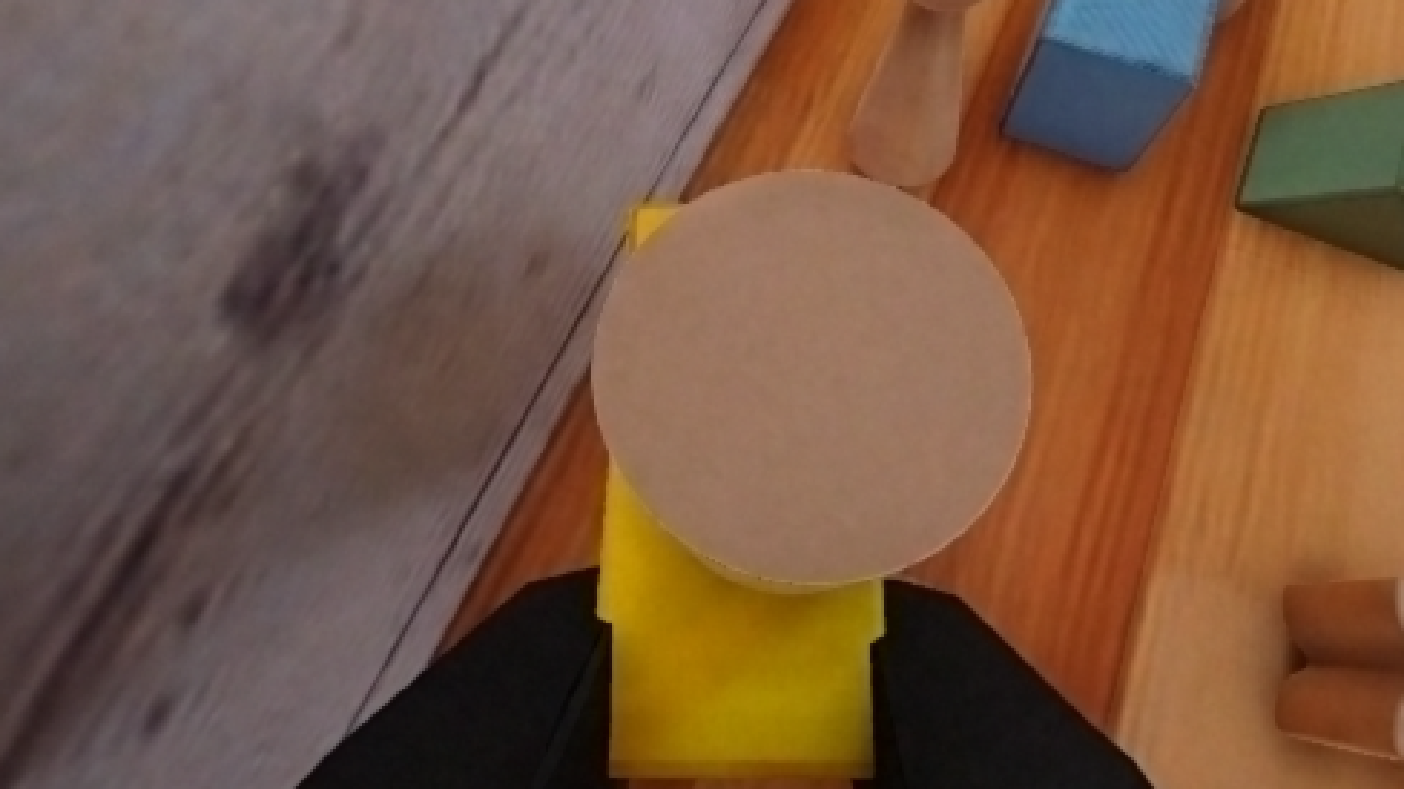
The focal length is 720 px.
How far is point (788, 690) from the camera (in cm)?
6.7
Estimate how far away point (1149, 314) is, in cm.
14.4
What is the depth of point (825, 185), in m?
0.05
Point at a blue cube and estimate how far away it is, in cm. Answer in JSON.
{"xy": [1121, 61], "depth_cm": 13.1}
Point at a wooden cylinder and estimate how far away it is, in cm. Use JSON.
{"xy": [831, 391], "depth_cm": 4.6}
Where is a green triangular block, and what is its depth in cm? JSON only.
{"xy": [1382, 164], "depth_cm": 13.6}
